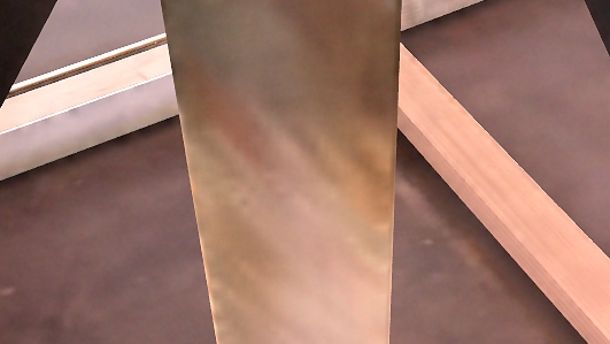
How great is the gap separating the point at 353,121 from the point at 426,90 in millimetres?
664

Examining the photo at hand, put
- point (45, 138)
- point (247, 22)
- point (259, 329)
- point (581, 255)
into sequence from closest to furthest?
point (247, 22), point (259, 329), point (581, 255), point (45, 138)

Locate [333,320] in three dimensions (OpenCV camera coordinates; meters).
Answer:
(0.003, 0.015, 0.106)

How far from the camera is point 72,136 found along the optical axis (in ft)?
2.401

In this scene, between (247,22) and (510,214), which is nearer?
(247,22)

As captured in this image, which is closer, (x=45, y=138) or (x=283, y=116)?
(x=283, y=116)

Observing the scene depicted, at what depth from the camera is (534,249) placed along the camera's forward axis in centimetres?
64.1

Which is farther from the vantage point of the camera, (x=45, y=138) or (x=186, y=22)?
(x=45, y=138)

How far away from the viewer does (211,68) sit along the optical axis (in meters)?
0.082

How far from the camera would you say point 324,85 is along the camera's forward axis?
0.083 metres

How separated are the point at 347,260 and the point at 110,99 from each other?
64.6cm

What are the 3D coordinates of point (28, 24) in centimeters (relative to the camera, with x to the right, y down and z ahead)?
(-2.4, -1.3, 8.9)

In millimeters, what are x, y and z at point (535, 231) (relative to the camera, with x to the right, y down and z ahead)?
(145, 37, 651)

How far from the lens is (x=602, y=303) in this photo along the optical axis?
2.008 feet

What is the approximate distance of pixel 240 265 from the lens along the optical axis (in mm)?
100

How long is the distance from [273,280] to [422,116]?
63.0 centimetres

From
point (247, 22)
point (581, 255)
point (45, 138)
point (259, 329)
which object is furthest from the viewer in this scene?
point (45, 138)

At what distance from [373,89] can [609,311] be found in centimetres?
55.9

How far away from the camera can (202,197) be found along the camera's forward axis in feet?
0.306

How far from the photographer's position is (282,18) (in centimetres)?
7.9

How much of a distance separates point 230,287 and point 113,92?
640 mm

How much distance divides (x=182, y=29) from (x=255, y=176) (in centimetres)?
1.7

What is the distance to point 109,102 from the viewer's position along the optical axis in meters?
0.728
